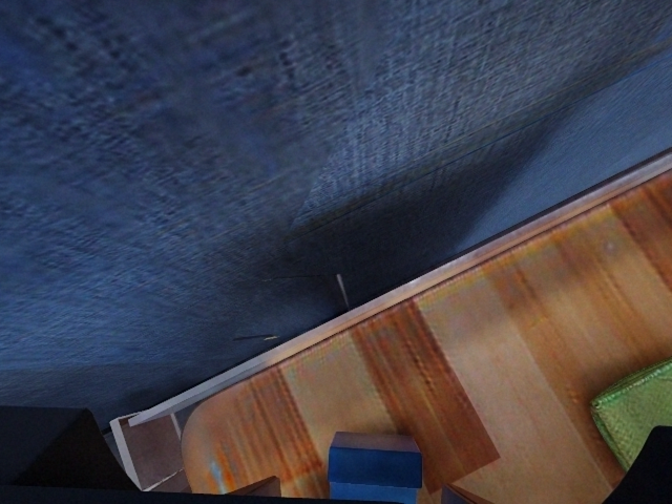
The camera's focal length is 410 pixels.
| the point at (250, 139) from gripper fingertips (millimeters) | 125 |
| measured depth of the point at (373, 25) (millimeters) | 111 |
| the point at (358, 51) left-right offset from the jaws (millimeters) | 3 left |
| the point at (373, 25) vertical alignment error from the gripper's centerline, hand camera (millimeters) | 146 up |
